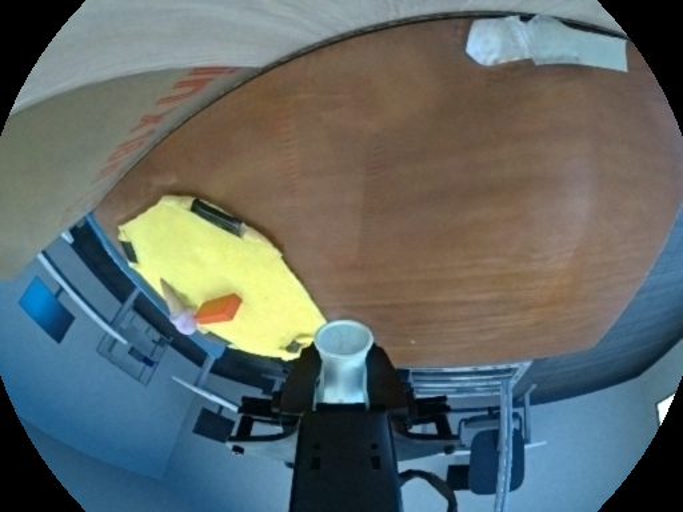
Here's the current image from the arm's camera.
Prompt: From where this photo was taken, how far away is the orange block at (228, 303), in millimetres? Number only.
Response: 240

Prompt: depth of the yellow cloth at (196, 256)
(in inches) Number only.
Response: 8.7

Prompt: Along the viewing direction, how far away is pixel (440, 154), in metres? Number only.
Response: 0.111

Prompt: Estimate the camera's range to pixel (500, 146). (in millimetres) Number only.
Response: 98

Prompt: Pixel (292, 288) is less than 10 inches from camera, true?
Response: yes

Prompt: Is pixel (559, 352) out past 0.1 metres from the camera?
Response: yes

